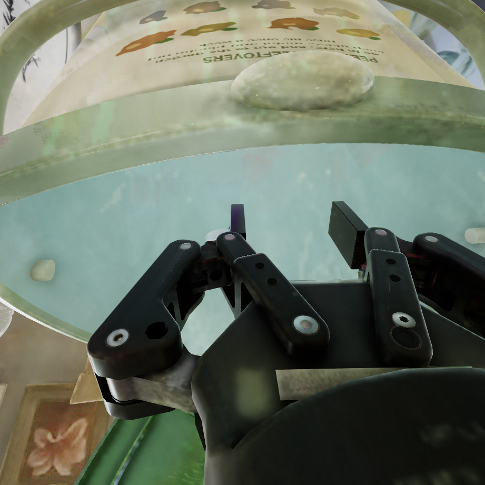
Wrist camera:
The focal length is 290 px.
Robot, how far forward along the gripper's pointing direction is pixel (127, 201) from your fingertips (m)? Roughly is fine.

0.06 m

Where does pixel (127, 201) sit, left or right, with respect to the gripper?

left

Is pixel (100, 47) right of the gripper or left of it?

left

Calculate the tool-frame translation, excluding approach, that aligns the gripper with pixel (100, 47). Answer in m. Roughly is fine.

left by 0.10 m, up by 0.09 m

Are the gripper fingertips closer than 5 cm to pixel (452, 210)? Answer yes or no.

no

